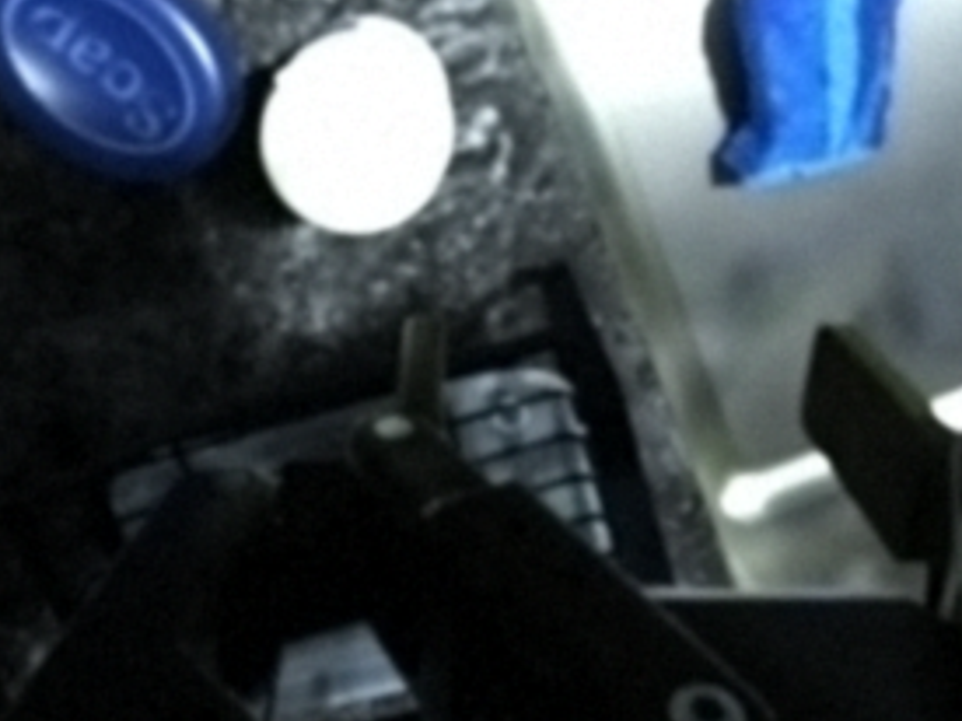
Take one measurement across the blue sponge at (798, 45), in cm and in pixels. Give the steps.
Physical size ≈ 7.1 cm
Edge pixels: (738, 40), (894, 54)
Apparent size = √((894 - 738)² + (54 - 40)²) = 157 px
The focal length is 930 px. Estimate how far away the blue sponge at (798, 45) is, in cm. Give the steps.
Depth = focal length · physical size / apparent size = 930 · 7.1 / 157 = 42.1 cm
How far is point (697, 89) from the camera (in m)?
0.437
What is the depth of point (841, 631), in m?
0.093
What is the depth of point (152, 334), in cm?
30.6
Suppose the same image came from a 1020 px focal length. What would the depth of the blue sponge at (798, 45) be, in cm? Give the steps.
Depth = focal length · physical size / apparent size = 1020 · 7.1 / 157 = 46.1 cm
